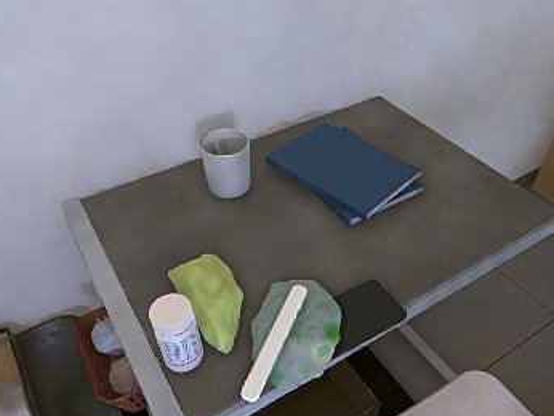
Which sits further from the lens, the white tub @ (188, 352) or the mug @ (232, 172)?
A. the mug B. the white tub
A
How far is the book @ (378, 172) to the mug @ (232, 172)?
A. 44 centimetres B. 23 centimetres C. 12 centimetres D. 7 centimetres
B
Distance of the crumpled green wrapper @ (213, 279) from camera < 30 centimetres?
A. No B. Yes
A
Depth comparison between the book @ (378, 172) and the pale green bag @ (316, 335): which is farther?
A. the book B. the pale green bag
A
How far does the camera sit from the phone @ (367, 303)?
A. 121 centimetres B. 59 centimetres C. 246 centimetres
B
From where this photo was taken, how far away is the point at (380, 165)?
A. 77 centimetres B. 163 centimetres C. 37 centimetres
A
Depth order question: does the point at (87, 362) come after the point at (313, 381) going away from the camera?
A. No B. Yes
A
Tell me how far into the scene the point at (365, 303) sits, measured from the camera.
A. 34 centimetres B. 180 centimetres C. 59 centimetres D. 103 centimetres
C
